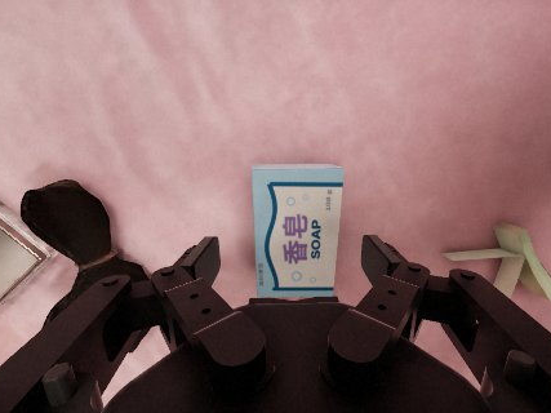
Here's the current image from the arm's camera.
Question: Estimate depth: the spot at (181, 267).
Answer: about 4.1 inches

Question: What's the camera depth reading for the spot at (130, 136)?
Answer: about 7.6 inches

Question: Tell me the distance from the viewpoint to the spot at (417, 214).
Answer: about 7.7 inches

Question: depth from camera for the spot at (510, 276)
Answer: about 7.5 inches

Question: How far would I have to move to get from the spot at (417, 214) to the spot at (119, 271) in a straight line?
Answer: about 9.6 inches

